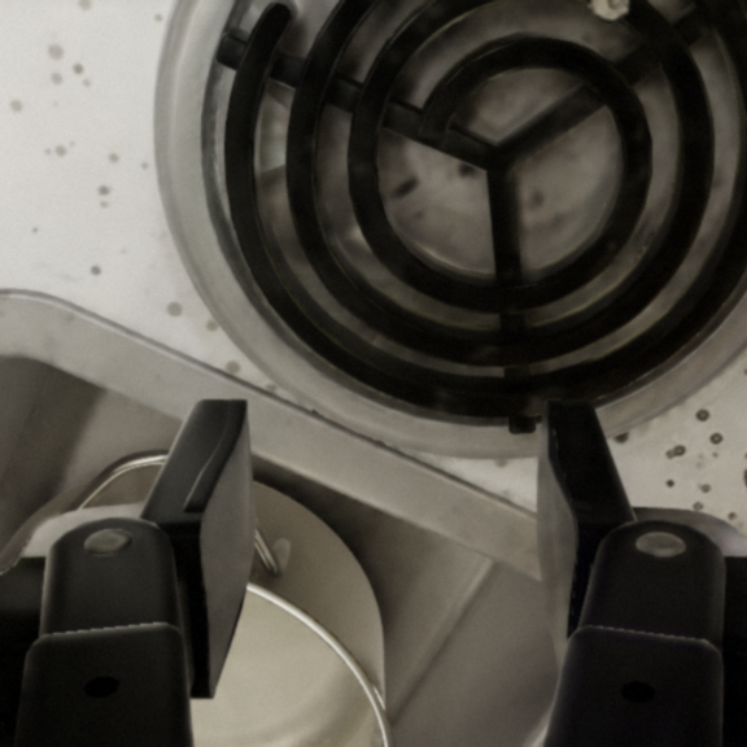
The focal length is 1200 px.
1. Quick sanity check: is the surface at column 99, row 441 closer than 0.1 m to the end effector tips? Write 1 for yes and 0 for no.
0
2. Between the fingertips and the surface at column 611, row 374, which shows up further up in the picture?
In the picture, the surface at column 611, row 374 appears further up.
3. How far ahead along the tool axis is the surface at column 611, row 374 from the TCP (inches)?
The surface at column 611, row 374 is 3.1 in ahead.
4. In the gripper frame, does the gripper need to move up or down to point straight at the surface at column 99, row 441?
It's down.
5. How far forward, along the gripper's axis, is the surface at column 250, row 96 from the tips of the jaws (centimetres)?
Something like 7.5 cm.
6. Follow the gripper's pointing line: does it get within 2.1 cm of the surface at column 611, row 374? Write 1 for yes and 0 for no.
0
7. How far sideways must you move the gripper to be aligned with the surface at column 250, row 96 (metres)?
From here, 0.027 m left.
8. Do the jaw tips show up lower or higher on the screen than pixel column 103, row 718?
The jaw tips are higher in the image.
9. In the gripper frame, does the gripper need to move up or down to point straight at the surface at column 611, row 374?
You'd move down.
